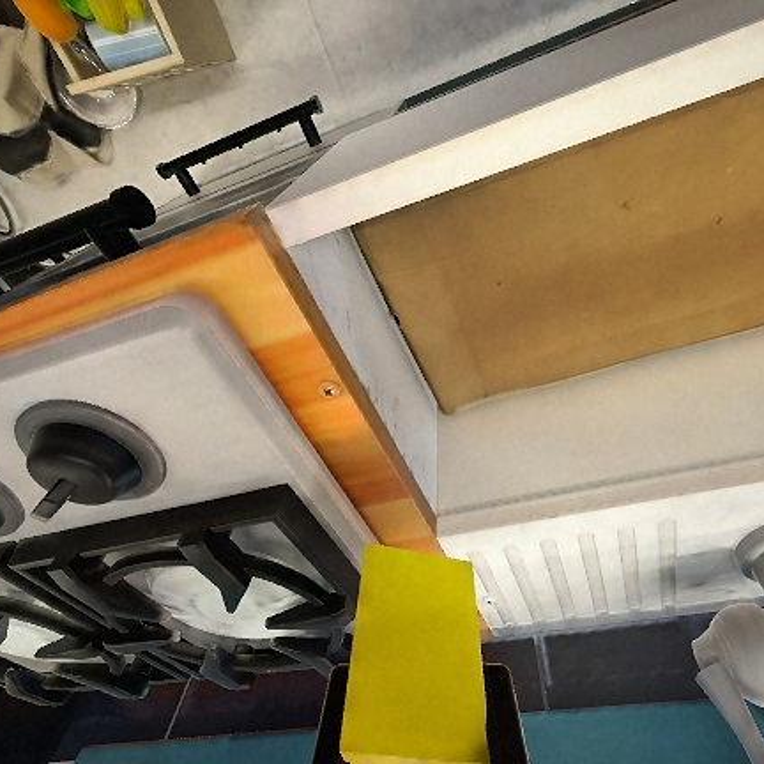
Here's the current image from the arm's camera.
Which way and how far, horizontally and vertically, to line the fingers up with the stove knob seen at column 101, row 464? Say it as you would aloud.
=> left: eleven centimetres and up: three centimetres
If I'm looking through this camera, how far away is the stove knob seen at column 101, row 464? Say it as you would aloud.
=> fourteen centimetres
